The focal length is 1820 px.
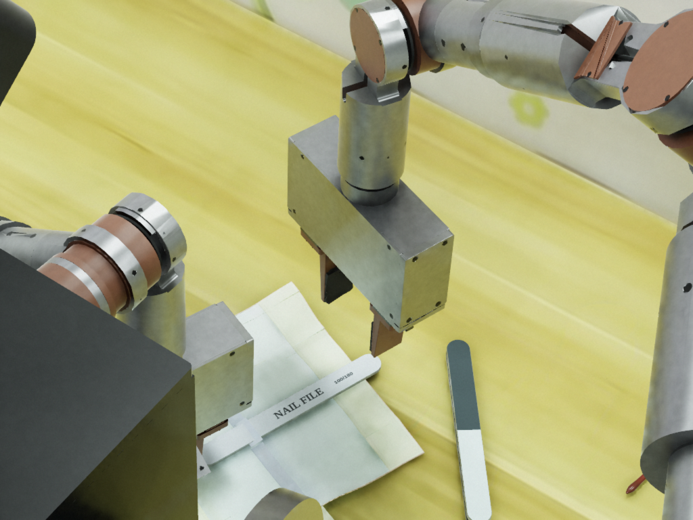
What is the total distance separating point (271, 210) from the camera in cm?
162.4

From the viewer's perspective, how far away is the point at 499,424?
1.482 metres

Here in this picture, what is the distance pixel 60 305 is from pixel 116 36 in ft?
3.074

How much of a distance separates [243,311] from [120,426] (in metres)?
0.709

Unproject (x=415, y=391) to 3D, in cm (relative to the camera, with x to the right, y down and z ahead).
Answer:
(5.7, 10.8, 150.1)

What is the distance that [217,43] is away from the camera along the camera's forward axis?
1.762m

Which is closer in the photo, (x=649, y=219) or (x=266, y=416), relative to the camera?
(x=266, y=416)

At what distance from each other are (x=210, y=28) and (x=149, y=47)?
0.064m

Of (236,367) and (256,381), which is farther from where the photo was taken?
(256,381)

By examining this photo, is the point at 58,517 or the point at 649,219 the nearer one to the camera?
the point at 58,517

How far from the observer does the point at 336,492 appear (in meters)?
1.424

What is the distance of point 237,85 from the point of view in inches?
67.93

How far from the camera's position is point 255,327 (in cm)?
151.8

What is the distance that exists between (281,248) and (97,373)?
0.764m

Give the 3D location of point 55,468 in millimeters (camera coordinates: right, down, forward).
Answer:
(-128, 92, 801)

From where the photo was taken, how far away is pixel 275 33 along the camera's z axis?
5.824 ft

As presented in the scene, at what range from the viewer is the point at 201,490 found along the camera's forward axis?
55.98 inches
